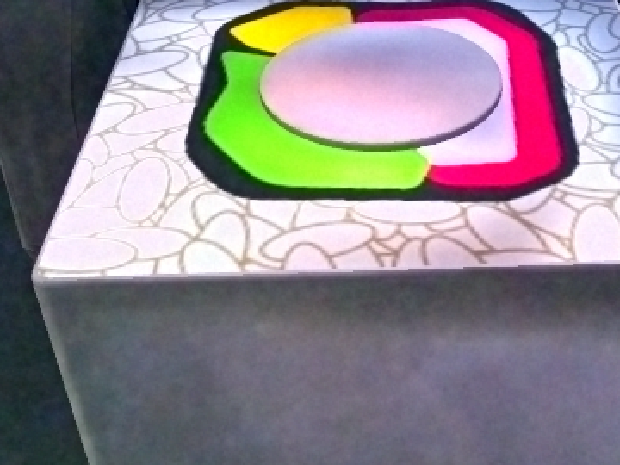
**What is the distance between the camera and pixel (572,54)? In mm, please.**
67 millimetres

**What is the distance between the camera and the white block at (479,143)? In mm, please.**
59 millimetres

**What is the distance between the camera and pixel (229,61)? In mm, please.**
69 millimetres

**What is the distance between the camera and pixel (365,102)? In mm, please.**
62 millimetres

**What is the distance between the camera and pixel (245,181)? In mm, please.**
57 millimetres

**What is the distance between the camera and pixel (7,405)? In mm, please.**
261 millimetres

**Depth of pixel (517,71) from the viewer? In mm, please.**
65 millimetres

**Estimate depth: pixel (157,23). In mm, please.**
74 millimetres

